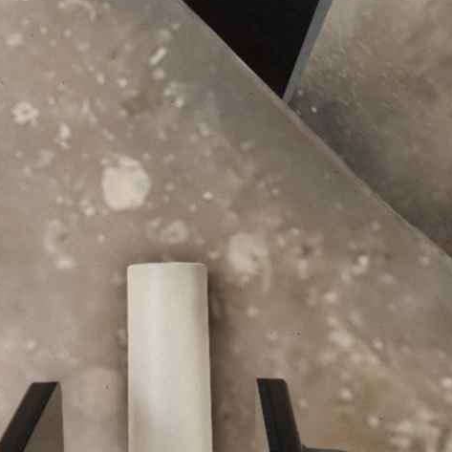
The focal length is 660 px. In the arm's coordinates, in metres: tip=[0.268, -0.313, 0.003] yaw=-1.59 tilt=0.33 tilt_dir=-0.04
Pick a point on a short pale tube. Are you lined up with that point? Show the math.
Short pale tube: pixel (182, 306)
Going straight down, the gripper lands at: (161, 410)
Error right in the picture ≈ 0.005 m
Error up in the picture ≈ 0.026 m
Picture right, in the arm's axes = (cos(yaw), sin(yaw)) = (cos(-1.59), sin(-1.59)) = (-0.019, -1.000)
Picture up, in the arm's axes = (-sin(yaw), cos(yaw)) = (1.000, -0.019)
Move = error right × picture right + error up × picture up = 0.005 × (-0.019, -1.000) + 0.026 × (1.000, -0.019) = (0.026, -0.005) m
Goal = tip + move = (0.268, -0.313) + (0.026, -0.005) = (0.294, -0.318) m
Length of the move = √(0.026² + (-0.005)²) = 0.026 m
Lined up (within 0.02 m)? 0.026 ≥ 0.02, so no
